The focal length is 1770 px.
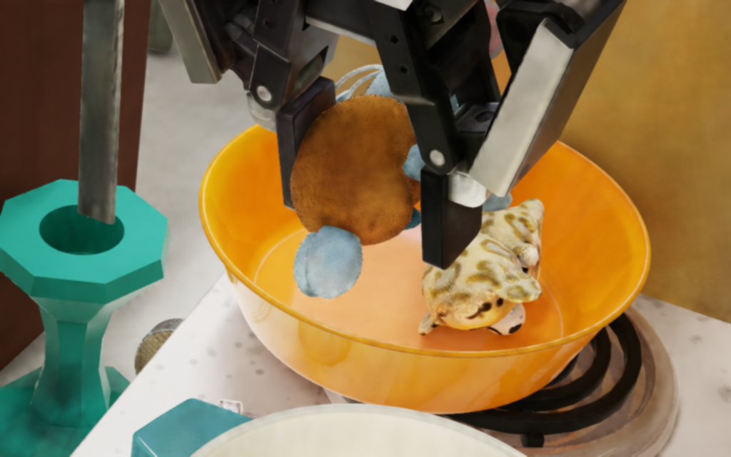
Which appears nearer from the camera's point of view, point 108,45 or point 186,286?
point 108,45

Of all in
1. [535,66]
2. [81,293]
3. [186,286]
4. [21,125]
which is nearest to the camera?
[535,66]

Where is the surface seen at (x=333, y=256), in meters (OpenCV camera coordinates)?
(-0.009, 0.008, 0.493)

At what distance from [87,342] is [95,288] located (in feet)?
0.313

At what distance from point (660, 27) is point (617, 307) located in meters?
0.119

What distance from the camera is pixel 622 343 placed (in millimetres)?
658

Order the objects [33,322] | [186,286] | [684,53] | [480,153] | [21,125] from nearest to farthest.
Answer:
[480,153] → [684,53] → [21,125] → [33,322] → [186,286]

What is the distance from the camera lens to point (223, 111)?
1880mm

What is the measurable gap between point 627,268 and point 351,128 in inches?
6.69

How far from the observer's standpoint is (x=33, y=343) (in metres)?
1.519

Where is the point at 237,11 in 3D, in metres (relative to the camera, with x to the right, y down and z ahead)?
(-0.037, -0.062, 0.507)

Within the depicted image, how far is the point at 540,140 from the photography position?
0.453 m

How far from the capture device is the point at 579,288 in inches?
25.86

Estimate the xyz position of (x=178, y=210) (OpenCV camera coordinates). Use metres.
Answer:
(-0.181, -0.018, 1.716)

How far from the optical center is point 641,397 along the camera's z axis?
2.113ft

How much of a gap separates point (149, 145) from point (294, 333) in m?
1.246

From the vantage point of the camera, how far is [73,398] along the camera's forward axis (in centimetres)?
138.3

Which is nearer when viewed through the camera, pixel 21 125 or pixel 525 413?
pixel 525 413

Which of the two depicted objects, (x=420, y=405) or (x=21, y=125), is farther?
(x=21, y=125)

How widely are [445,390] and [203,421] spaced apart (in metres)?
0.115

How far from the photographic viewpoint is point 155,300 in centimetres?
159.3

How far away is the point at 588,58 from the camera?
1.441 ft

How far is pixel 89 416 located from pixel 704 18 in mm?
855
